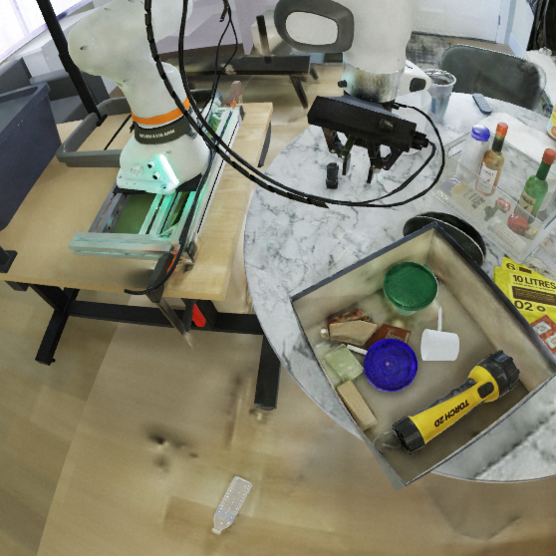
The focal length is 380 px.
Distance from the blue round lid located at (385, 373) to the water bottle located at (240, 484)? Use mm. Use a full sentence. Going straight from the water bottle located at (240, 484) to the blue round lid located at (385, 373) covers 780mm.
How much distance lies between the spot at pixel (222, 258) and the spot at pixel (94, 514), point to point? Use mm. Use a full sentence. The distance separating the spot at pixel (222, 258) and the spot at pixel (94, 514) is roughly 1157mm.
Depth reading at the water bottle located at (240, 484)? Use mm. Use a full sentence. The water bottle located at (240, 484) lies at roughly 1093mm from the camera.
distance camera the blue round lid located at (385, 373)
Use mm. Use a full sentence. The blue round lid located at (385, 373) appears at a camera distance of 570mm.
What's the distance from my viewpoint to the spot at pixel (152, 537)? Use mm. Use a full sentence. The spot at pixel (152, 537) has a depth from the camera of 1062mm.
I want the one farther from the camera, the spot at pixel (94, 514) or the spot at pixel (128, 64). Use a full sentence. Of the spot at pixel (94, 514) and the spot at pixel (128, 64), the one sitting further away is the spot at pixel (94, 514).
